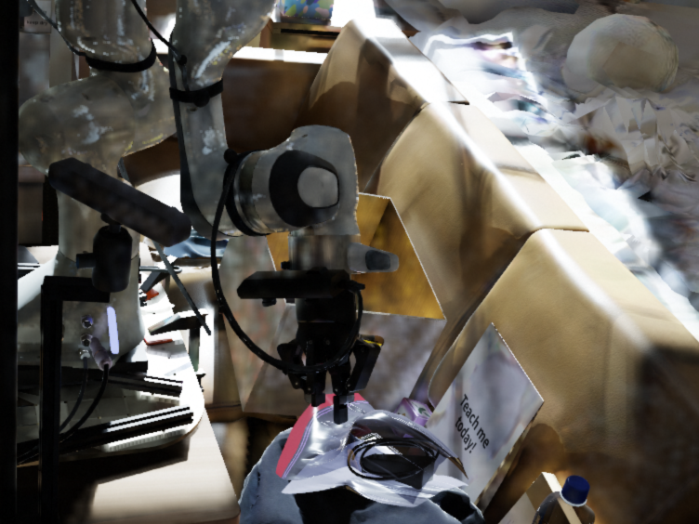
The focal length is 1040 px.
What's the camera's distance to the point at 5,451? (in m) About 1.2 metres
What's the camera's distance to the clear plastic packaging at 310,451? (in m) About 1.2 metres
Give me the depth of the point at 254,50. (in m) About 2.9 metres
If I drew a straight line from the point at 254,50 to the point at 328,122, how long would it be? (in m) About 0.4 metres
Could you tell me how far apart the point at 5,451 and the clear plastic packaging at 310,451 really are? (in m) About 0.3 metres
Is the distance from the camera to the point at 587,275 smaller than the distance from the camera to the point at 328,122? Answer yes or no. Yes
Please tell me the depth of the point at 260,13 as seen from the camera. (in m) About 1.1 metres
